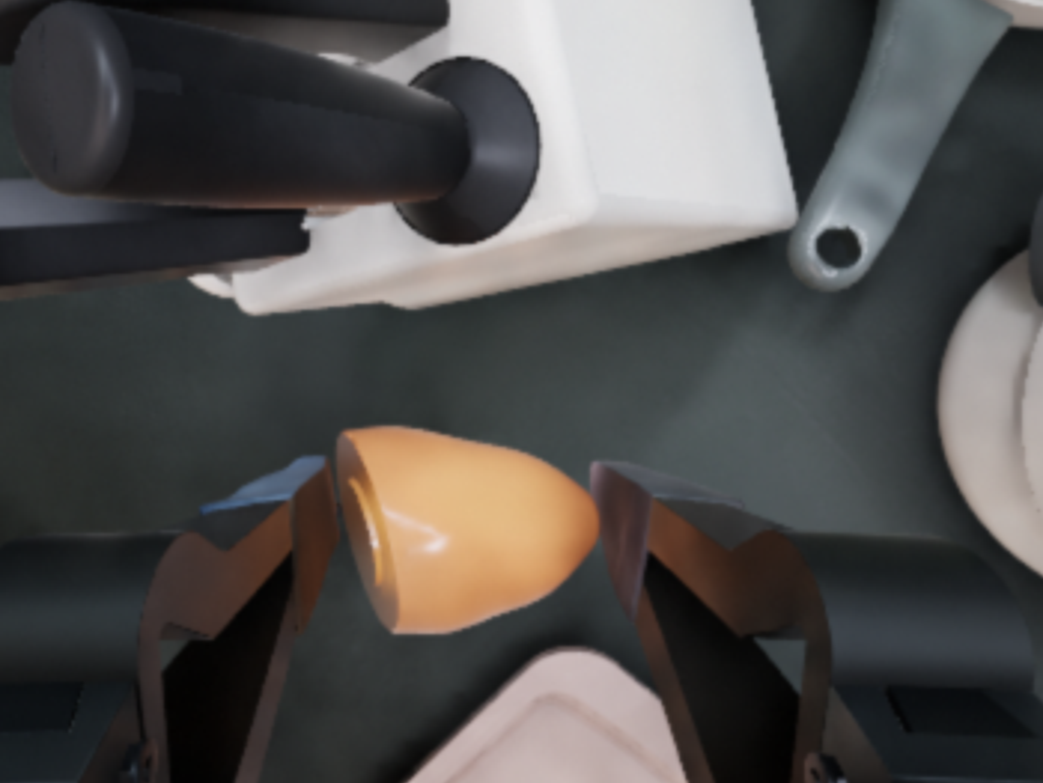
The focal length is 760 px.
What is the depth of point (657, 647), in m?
0.119
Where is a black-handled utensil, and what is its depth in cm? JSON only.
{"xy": [132, 120], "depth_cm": 5.2}
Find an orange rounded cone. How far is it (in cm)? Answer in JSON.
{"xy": [454, 531], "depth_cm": 12.3}
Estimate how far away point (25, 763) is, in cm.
6.4
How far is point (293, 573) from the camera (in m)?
0.126
